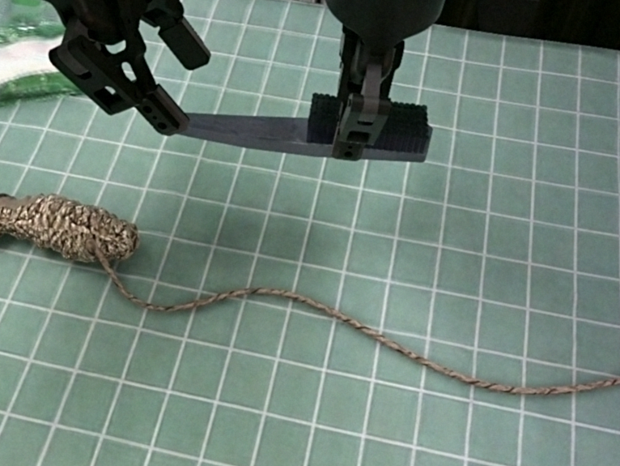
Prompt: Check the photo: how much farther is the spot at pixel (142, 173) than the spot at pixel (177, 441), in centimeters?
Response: 14.3 cm.

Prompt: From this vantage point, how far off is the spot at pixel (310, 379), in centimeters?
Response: 65.0 cm.

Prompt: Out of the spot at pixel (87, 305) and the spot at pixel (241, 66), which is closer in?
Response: The spot at pixel (87, 305).

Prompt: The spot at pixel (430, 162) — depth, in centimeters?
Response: 78.6 cm.

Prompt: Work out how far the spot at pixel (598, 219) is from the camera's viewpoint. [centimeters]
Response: 76.1 cm.

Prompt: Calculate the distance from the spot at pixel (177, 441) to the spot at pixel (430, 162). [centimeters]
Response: 35.4 cm.

